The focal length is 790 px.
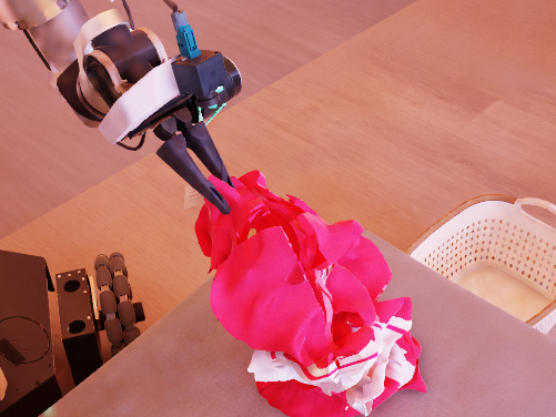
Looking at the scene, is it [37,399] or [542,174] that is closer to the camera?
[37,399]

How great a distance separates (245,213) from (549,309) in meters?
0.664

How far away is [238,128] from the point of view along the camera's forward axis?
1784 millimetres

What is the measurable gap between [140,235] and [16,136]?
470mm

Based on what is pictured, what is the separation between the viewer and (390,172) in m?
1.647

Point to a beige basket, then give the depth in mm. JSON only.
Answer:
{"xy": [533, 296], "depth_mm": 1365}

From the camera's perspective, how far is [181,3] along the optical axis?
7.398 ft

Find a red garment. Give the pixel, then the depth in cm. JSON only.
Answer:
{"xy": [309, 277], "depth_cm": 66.3}

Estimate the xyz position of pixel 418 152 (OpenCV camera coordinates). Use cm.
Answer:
(30.3, -12.0, 169.6)

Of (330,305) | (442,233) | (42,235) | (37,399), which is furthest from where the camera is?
(42,235)

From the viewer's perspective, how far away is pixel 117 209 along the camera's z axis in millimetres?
1584

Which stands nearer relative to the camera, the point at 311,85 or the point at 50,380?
the point at 50,380

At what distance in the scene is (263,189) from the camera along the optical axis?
2.261ft

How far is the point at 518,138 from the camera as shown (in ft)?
5.657

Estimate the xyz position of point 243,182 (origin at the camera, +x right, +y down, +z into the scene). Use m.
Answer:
(-0.031, -0.023, 0.708)

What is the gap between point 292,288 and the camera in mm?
650

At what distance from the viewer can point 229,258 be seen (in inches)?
26.02

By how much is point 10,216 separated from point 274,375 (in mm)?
1064

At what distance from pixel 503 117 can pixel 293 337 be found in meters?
1.291
